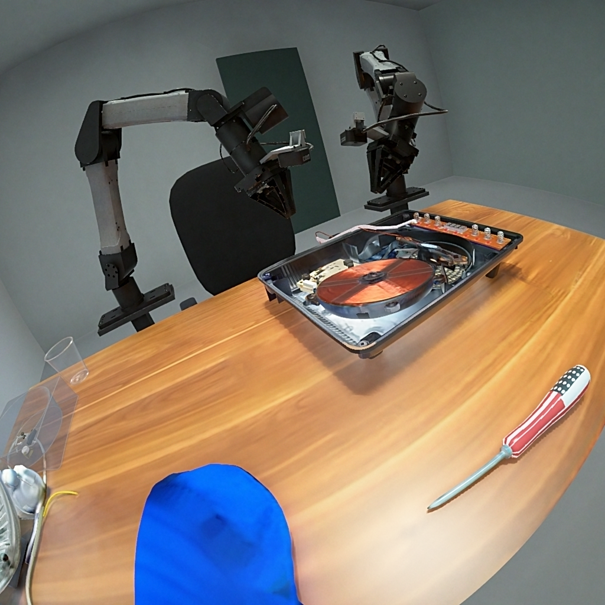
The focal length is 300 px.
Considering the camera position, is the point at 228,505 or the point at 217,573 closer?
the point at 217,573

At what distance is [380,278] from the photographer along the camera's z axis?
0.365 m

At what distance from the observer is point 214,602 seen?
0.114 meters

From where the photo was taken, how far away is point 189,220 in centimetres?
90.5

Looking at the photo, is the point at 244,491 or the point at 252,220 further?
the point at 252,220

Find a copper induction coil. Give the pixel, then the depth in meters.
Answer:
[349, 288], 0.373 meters

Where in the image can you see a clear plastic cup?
(70, 358)

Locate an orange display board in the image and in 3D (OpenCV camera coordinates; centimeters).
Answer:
(438,225), at (24.4, -13.8, 49.1)

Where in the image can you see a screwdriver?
(564, 386)

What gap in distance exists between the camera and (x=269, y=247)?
1.072m

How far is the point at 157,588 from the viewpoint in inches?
4.42

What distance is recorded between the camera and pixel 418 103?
407mm

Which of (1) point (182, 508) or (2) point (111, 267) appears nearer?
(1) point (182, 508)

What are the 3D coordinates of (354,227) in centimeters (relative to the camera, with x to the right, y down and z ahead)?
(9.5, -13.6, 53.3)

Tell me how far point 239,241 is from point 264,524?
0.932 metres

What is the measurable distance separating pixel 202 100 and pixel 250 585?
0.603 metres

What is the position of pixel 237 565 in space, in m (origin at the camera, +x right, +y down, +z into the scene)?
(-0.043, 0.172, 0.141)

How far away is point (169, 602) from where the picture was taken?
0.107 metres

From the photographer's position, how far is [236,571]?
0.450 feet

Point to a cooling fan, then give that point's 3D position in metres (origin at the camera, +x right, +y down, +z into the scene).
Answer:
(433,251), at (0.189, -0.073, 0.402)

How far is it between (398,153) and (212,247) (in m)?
0.688

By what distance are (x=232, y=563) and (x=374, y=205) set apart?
0.859 metres
